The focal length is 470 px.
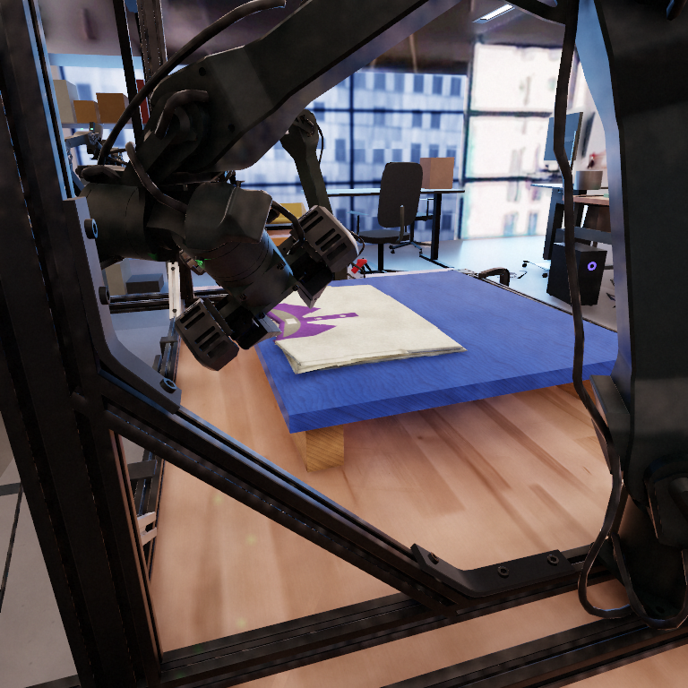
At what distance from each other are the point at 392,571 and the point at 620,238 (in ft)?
0.80

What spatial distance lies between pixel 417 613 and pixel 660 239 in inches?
10.69

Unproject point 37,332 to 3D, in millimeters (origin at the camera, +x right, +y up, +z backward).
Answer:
(-124, 5, -190)

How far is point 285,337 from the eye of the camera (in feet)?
1.96

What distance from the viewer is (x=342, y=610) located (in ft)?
1.04

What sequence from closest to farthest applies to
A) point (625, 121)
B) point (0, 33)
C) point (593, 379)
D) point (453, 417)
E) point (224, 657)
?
point (0, 33) < point (625, 121) < point (224, 657) < point (593, 379) < point (453, 417)

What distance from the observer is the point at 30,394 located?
0.20m

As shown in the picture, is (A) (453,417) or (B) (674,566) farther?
(A) (453,417)

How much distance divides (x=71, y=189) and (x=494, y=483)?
434mm

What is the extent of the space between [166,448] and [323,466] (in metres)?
0.29

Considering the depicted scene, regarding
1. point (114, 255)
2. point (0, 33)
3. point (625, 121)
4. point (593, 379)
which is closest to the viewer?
point (0, 33)

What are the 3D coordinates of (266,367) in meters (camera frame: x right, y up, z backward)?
(-0.091, -0.028, -0.549)

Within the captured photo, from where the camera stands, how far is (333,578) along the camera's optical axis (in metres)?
0.37

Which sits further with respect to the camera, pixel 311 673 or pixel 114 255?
pixel 114 255

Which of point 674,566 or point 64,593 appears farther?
point 674,566

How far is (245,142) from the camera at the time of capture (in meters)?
0.29

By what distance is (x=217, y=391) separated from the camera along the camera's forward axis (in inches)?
26.16

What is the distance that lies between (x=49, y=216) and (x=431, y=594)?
0.31 metres

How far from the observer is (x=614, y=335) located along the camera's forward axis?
622mm

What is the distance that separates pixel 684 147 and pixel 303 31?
20.8 centimetres

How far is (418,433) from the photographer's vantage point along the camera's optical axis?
0.56 meters

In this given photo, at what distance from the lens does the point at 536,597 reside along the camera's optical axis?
1.123 ft

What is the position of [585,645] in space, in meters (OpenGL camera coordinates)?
(0.154, -0.192, -0.298)
